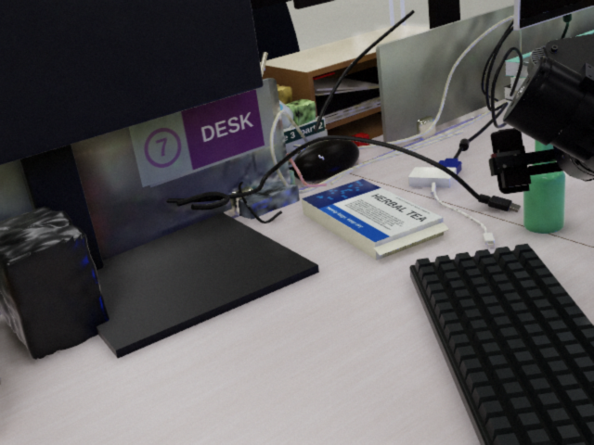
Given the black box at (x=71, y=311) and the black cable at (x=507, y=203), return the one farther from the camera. The black cable is the more distant one.
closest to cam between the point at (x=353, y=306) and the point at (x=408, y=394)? Should be the point at (x=408, y=394).
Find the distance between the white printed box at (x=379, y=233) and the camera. I'd say 86.7 centimetres.
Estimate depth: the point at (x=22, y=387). It's 71.3 centimetres away.
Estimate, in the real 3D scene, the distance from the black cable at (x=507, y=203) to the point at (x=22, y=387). My estimate is 60.6 centimetres.
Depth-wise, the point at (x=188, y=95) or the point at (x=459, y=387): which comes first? The point at (x=459, y=387), I think.
